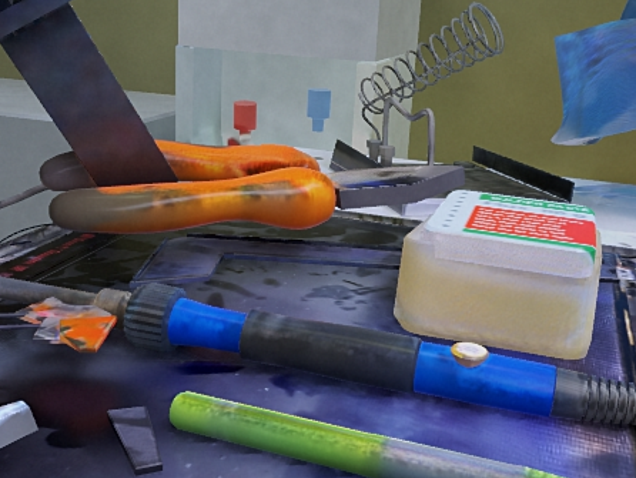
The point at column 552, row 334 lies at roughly 0.223 m from the camera.
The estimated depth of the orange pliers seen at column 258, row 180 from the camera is 0.276 m.
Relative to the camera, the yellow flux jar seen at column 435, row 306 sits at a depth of 0.231 m.
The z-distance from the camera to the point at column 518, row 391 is 0.190 m.
